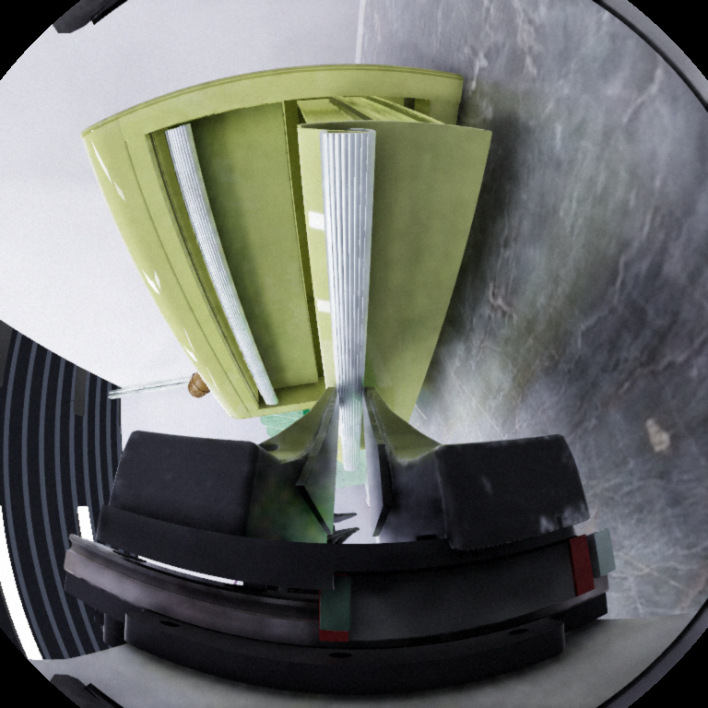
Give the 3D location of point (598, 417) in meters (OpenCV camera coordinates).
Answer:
(0.076, 0.020, 0.074)

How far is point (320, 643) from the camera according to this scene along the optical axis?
2.3 centimetres

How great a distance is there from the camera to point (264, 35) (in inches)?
7.60

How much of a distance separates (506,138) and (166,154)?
15.5cm

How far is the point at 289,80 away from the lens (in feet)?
0.29

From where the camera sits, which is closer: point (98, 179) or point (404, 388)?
point (98, 179)

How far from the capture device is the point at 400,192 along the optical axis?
8.5cm

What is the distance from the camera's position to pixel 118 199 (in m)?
0.10

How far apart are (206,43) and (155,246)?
0.29 meters

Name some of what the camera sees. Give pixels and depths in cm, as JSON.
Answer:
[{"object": "yellow green drawer cabinet", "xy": [318, 265], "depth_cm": 9.3}]

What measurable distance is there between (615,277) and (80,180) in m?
0.56

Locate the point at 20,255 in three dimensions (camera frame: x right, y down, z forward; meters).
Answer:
(-0.637, -0.188, 0.316)

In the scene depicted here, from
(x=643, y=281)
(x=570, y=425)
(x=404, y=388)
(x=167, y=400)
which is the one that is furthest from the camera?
(x=167, y=400)

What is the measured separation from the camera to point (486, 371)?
0.472 ft

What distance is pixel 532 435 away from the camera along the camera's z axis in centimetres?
11.0

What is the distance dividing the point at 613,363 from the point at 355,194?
0.278 feet

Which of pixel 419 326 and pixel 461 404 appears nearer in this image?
pixel 419 326

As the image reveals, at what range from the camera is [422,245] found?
0.10 m
